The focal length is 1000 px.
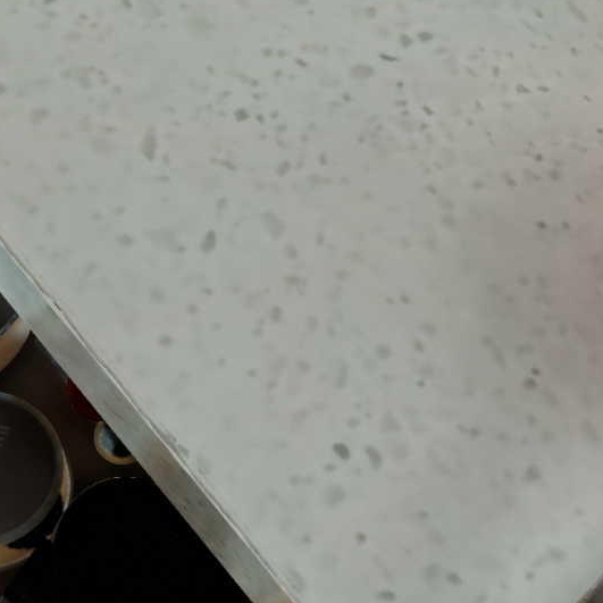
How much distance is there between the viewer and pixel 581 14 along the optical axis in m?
0.247

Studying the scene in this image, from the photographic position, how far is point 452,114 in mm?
228

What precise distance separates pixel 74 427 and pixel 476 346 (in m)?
0.178

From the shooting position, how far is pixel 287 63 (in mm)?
224

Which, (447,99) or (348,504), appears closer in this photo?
(348,504)

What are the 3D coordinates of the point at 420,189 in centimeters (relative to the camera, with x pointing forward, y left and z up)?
(21.9, -2.6, 2.5)

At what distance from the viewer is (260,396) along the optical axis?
0.640 ft

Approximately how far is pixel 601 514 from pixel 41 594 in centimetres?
18.1

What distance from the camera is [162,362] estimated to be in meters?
0.194

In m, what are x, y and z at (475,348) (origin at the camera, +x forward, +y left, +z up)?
(0.208, -0.036, -0.010)

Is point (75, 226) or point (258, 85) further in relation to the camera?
point (258, 85)

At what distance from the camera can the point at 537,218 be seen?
0.223 m

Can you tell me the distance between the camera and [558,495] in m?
0.200

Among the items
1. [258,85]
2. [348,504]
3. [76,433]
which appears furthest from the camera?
[76,433]

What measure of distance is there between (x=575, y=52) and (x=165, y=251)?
0.374 ft

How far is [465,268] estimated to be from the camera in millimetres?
214

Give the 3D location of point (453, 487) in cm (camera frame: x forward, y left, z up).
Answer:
(19.6, -3.0, -3.7)

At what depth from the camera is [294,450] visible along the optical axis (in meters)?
0.193

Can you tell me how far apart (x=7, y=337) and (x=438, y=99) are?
0.521ft

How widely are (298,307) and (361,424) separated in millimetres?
27

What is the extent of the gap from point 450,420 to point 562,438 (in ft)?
0.081

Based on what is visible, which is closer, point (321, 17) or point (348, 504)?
point (348, 504)

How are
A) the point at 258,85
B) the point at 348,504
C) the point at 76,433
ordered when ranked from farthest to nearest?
the point at 76,433
the point at 258,85
the point at 348,504
